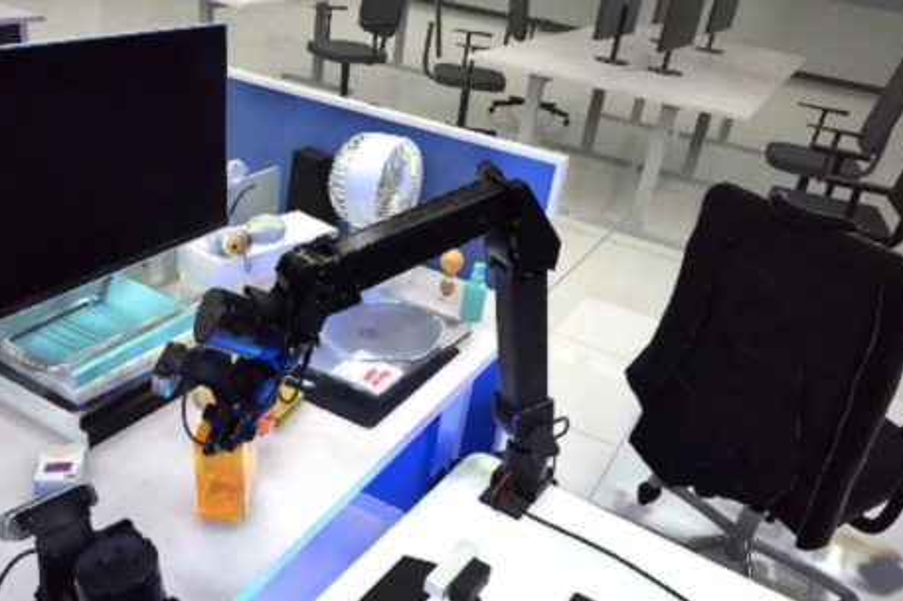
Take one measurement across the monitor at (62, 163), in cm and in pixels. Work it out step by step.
Real size ~ 41.4 cm
Endpoints: (49, 39), (84, 363)
Size in pixels = sqrt((84 - 49)**2 + (363 - 39)**2) = 326 px
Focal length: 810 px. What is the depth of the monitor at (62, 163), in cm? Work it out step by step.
Distance from the camera = focal length * real size / size in pixels = 810 * 41.4 / 326 = 102.9 cm
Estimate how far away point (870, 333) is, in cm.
136.2
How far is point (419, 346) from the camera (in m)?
1.396
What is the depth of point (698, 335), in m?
1.652
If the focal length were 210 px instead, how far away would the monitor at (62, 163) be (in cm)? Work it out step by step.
Distance from the camera = focal length * real size / size in pixels = 210 * 41.4 / 326 = 26.7 cm
